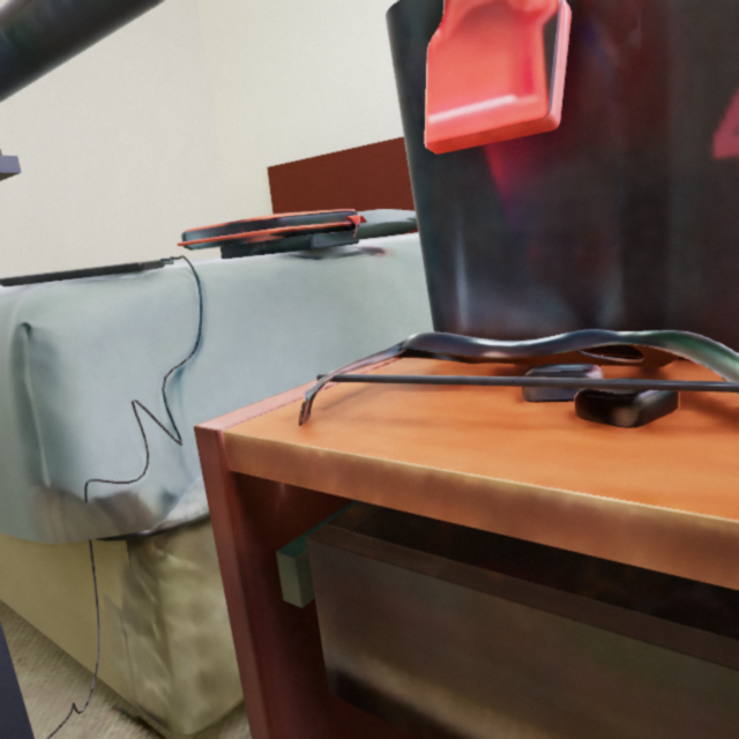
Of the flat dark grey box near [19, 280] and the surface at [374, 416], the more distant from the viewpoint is the flat dark grey box near [19, 280].
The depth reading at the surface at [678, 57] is 19.4 centimetres.
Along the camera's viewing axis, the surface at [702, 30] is 18.7 centimetres out.
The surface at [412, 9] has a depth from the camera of 25.2 centimetres.
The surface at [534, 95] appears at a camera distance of 20.6 centimetres.
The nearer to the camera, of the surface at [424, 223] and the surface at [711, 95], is the surface at [711, 95].
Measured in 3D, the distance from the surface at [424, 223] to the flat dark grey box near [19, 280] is 55.3 centimetres.
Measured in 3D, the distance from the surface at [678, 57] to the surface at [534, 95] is 4.7 centimetres.
